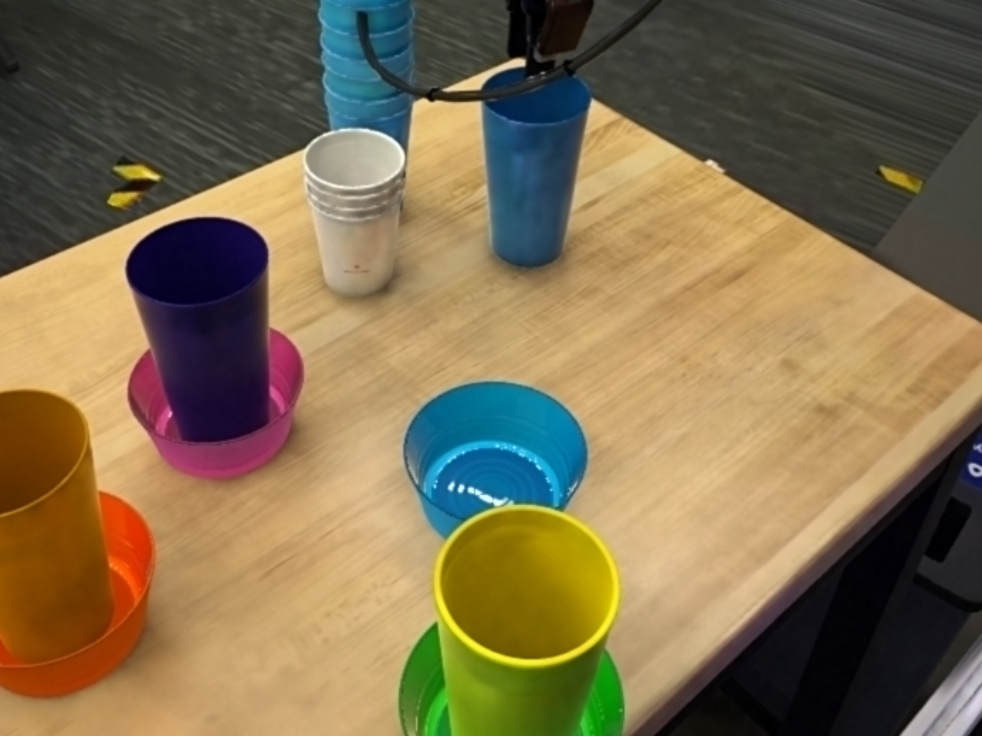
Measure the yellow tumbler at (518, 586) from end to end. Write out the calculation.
Real size: about 8.7 cm
Opposite edges: (434, 586), (619, 586)
Apparent size = 619 - 434 = 185 px
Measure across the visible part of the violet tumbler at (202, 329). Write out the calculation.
Real size: about 7.9 cm
Opposite edges: (144, 330), (269, 329)
Apparent size = sqrt((269 - 144)^2 + (330 - 329)^2) = 125 px
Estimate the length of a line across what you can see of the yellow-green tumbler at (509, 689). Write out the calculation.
Real size: about 6.9 cm
Opposite edges: (445, 681), (587, 700)
Apparent size = sqrt((587 - 445)^2 + (700 - 681)^2) = 143 px
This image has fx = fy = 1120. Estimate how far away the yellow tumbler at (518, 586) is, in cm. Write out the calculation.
Depth = focal length * real size / apparent size = 1120 * 8.7 / 185 = 52.7 cm
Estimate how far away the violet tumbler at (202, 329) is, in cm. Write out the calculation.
Depth = focal length * real size / apparent size = 1120 * 7.9 / 125 = 70.8 cm
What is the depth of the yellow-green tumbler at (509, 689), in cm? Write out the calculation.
Depth = focal length * real size / apparent size = 1120 * 6.9 / 143 = 54.0 cm
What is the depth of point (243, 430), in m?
0.76
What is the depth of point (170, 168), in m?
2.65
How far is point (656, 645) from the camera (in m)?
0.67
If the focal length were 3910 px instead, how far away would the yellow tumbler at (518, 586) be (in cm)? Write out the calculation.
Depth = focal length * real size / apparent size = 3910 * 8.7 / 185 = 183.9 cm
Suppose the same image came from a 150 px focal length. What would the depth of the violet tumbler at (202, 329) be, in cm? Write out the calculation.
Depth = focal length * real size / apparent size = 150 * 7.9 / 125 = 9.5 cm
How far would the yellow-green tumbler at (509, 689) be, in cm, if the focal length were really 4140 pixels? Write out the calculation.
Depth = focal length * real size / apparent size = 4140 * 6.9 / 143 = 199.8 cm
